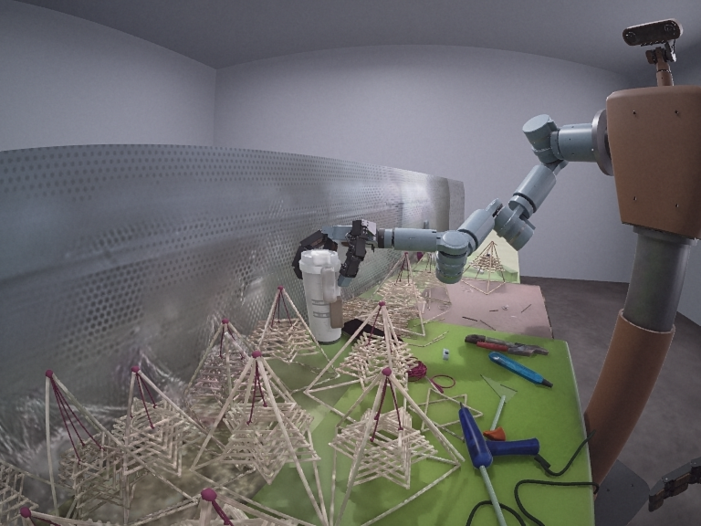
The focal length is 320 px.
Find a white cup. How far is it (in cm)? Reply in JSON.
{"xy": [329, 309], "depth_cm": 62.2}
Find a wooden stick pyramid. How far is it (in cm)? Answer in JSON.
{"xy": [168, 415], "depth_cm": 31.5}
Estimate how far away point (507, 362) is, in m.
0.580
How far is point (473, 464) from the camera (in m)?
0.339
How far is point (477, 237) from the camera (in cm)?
68.6
